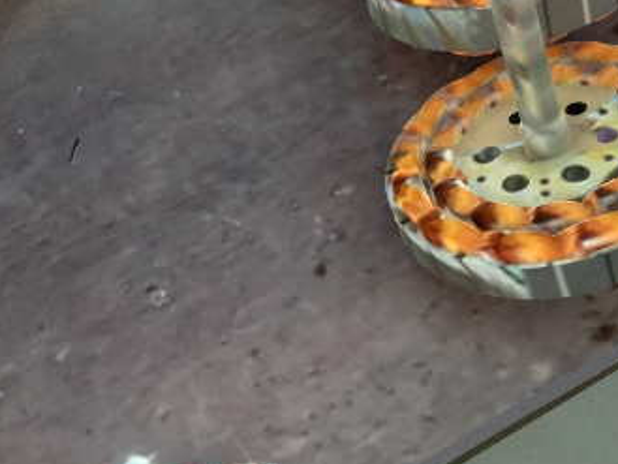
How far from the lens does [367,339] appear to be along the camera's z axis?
42.5 cm

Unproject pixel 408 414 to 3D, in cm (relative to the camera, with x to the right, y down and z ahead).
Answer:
(3.5, 6.4, 40.6)

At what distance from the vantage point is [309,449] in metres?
0.405

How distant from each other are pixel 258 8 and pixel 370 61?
0.066 m

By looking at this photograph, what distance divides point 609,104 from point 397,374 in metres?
0.128

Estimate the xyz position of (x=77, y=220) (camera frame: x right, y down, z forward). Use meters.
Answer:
(-0.097, -0.005, 0.477)

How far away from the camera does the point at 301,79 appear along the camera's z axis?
501 mm

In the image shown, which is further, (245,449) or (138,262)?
(138,262)

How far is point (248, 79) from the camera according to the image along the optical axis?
1.658 feet

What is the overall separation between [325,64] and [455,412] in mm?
175

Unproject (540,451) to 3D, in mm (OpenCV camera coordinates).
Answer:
(136, 129, 677)

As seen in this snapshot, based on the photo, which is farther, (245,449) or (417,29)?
(417,29)

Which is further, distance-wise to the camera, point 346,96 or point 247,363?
point 346,96

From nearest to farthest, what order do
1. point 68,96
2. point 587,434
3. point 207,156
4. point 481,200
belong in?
point 481,200 < point 207,156 < point 68,96 < point 587,434

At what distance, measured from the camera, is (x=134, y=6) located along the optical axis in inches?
21.40

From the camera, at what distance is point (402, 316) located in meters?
0.428

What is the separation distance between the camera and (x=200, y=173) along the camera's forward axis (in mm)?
480

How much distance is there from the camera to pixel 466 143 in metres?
0.431

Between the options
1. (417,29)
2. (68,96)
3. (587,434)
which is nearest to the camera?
(417,29)

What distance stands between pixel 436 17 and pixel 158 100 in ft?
0.448

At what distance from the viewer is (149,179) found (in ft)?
1.585

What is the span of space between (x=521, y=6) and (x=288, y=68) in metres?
0.158

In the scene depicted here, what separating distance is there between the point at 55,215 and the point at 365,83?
0.145 meters
